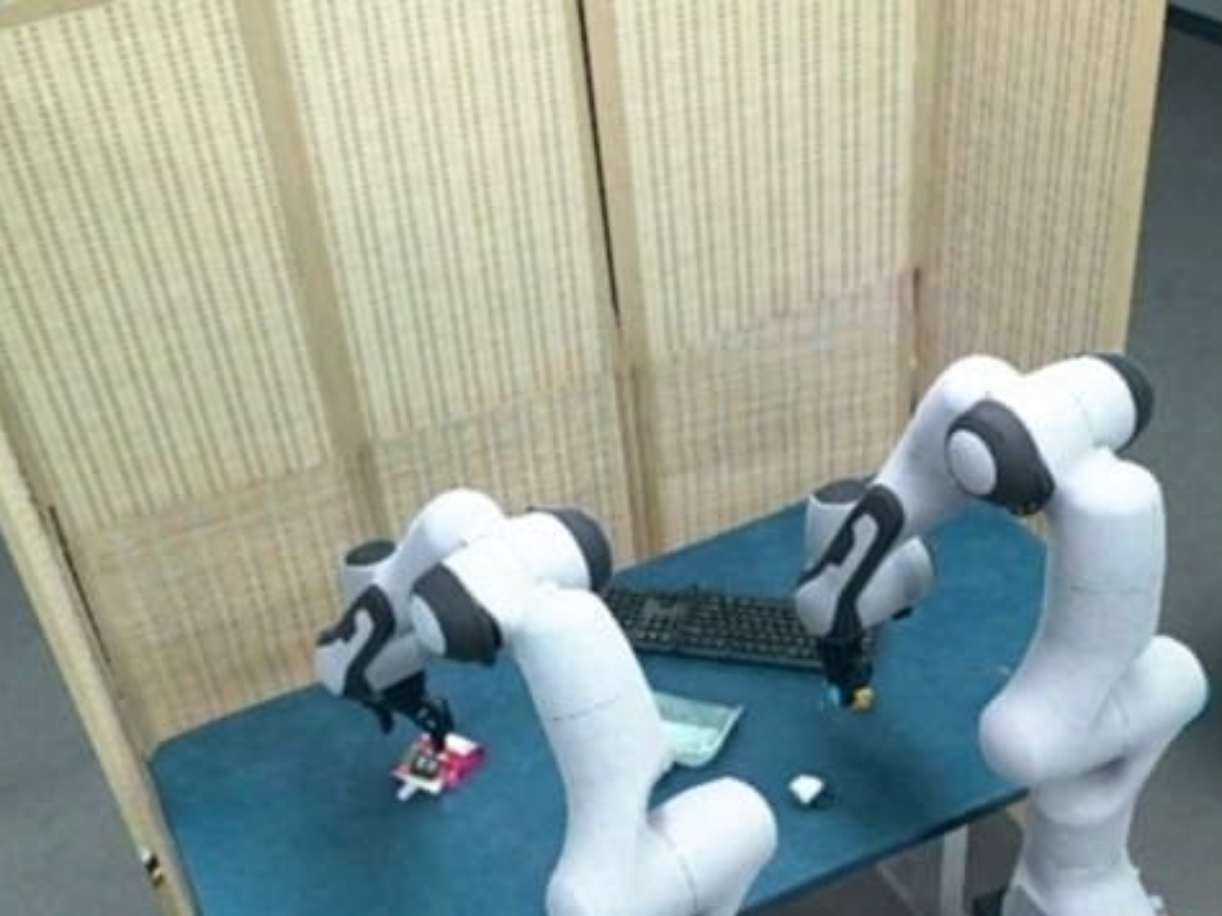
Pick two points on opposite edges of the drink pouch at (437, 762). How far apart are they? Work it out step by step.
Physical span ~ 10.0 cm
Edge pixels: (414, 786), (461, 738)
Span in the image = sqrt((461 - 414)**2 + (786 - 738)**2) = 67 px
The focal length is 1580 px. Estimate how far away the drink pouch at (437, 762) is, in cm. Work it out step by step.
Depth = focal length * physical span / span in the image = 1580 * 10.0 / 67 = 235.8 cm
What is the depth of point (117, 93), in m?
2.151
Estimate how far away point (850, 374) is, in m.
2.789
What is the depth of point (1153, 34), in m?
1.939
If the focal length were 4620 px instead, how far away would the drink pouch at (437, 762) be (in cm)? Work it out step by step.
Depth = focal length * physical span / span in the image = 4620 * 10.0 / 67 = 689.6 cm
